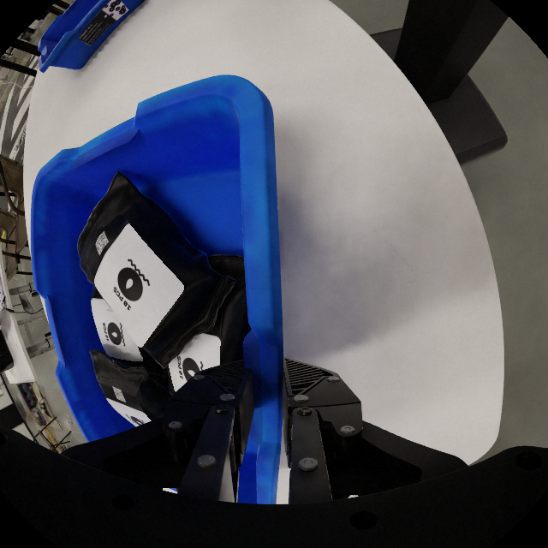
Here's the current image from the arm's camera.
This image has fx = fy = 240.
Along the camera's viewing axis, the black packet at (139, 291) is 13 cm out.
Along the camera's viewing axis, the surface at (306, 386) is 9 cm out.
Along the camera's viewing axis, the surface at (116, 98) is 19 cm out.
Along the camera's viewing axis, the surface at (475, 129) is 47 cm out.
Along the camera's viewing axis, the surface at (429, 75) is 36 cm out.
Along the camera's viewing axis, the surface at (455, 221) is 13 cm out.
